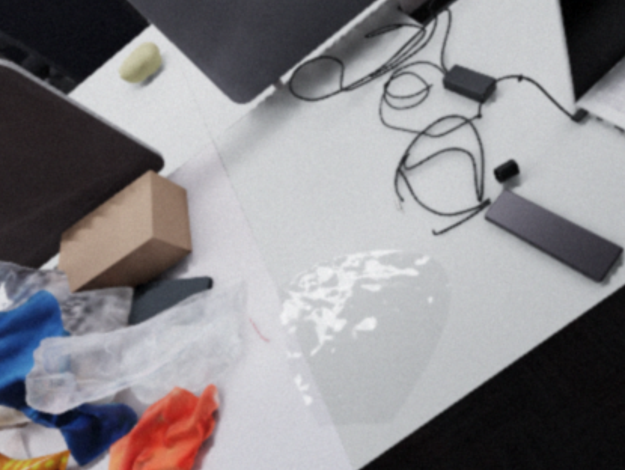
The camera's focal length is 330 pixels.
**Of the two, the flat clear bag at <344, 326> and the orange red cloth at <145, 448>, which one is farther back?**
the orange red cloth

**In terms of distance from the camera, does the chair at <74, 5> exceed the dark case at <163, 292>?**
yes

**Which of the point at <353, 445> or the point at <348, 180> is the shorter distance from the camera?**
the point at <353, 445>

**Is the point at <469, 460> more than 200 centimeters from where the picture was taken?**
no

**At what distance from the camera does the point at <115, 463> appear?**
~59.9 centimeters

